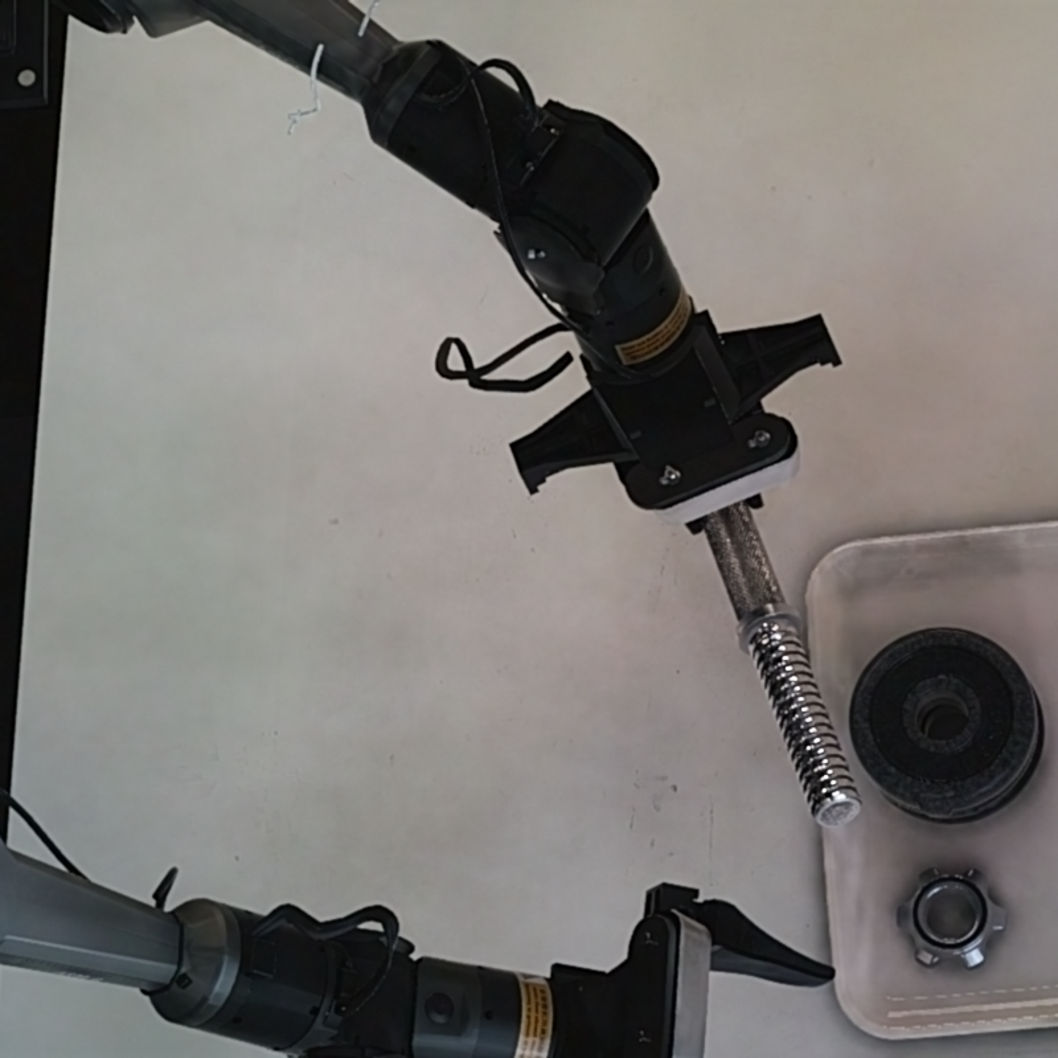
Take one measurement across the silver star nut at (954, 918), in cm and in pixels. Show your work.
Real size ≈ 5.5 cm
Edge pixels: (896, 917), (1007, 920)
Apparent size = √((1007 − 896)² + (920 − 917)²) = 111 px
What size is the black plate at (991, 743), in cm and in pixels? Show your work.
Real size ≈ 9.4 cm
Edge pixels: (876, 785), (1008, 653)
Apparent size = √((1008 − 876)² + (785 − 653)²) = 187 px
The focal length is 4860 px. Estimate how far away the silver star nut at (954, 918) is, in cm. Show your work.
Depth = focal length × real size ÷ apparent size = 4860 × 5.5 ÷ 111 = 240.8 cm
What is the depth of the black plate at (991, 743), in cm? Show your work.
Depth = focal length × real size ÷ apparent size = 4860 × 9.4 ÷ 187 = 244.3 cm
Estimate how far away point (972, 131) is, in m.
2.57
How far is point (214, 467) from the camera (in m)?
2.56
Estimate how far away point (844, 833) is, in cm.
244.7
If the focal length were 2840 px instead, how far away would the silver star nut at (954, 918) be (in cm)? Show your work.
Depth = focal length × real size ÷ apparent size = 2840 × 5.5 ÷ 111 = 140.7 cm
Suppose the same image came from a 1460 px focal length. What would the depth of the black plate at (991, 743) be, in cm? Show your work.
Depth = focal length × real size ÷ apparent size = 1460 × 9.4 ÷ 187 = 73.4 cm
